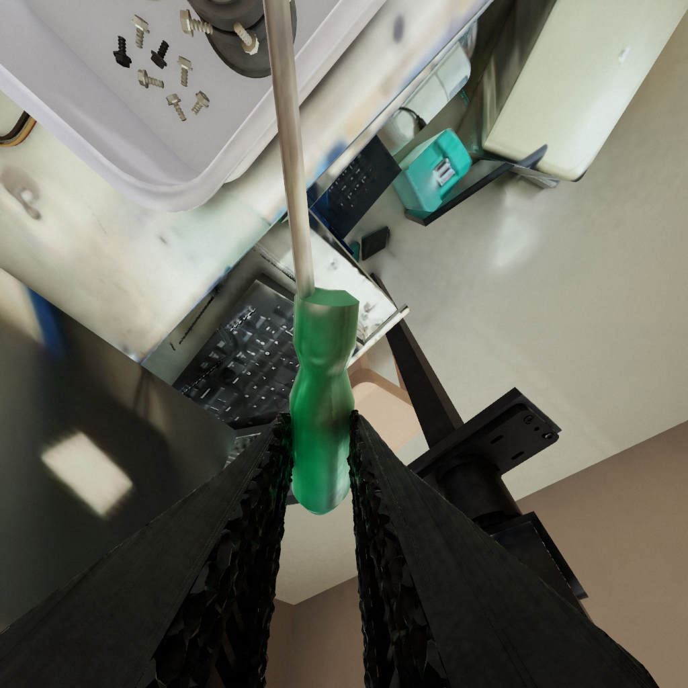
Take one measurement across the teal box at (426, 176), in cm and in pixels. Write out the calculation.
Physical size ~ 24.0 cm
Edge pixels: (402, 201), (461, 142)
Size in pixels = sqrt((461 - 402)**2 + (201 - 142)**2) = 83 px
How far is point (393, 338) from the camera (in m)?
0.58
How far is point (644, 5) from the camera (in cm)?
52.1
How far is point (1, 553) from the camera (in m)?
0.13
